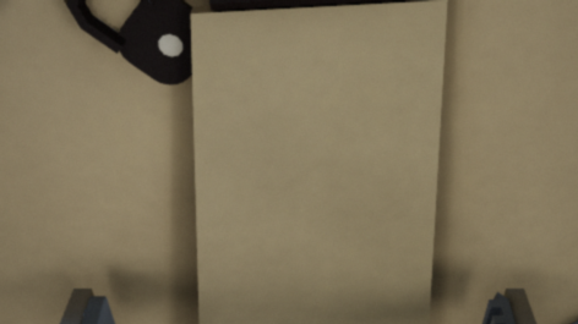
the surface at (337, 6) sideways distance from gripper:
0.6 cm right
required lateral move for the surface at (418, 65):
right
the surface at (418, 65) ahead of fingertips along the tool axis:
0.5 cm
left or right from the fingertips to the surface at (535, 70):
right
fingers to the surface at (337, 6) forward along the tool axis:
0.6 cm
